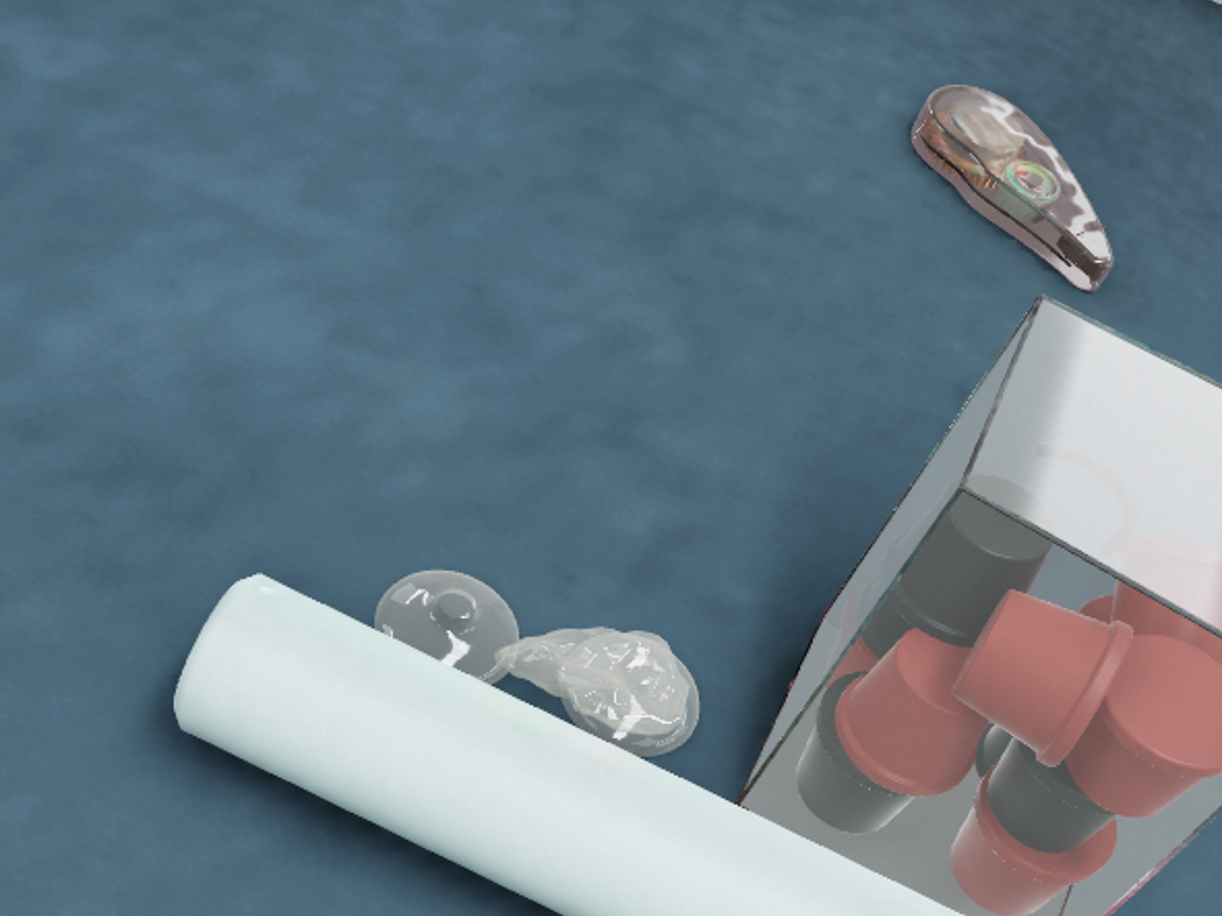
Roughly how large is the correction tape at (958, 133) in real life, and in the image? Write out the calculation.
Real span ≈ 8.5 cm
Edges: (930, 95), (1112, 268)
Span in pixels = √((1112 - 930)² + (268 - 95)²) = 251 px
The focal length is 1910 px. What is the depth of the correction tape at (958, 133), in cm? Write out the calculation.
Distance from the camera = focal length · real span / span in pixels = 1910 · 8.5 / 251 = 64.7 cm
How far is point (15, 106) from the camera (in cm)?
52.3
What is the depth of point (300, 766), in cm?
39.4
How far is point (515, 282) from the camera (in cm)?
53.7
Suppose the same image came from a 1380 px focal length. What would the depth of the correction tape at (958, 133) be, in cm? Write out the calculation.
Distance from the camera = focal length · real span / span in pixels = 1380 · 8.5 / 251 = 46.7 cm
